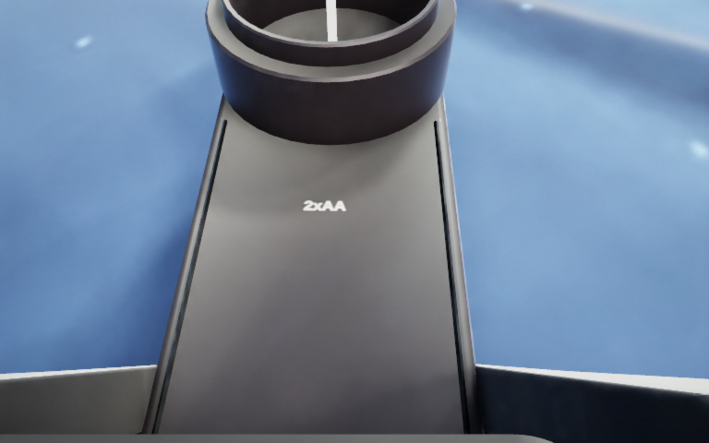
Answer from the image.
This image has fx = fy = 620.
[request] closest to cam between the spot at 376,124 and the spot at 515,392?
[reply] The spot at 515,392.
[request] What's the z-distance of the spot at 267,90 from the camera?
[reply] About 12.9 centimeters.
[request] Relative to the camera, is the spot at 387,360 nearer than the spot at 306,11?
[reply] Yep.
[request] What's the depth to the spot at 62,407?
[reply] About 7.4 centimeters.
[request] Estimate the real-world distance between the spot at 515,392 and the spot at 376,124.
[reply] About 7.1 centimeters.
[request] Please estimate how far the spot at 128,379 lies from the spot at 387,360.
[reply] About 4.0 centimeters.
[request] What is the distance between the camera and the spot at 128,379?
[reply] About 9.2 centimeters.
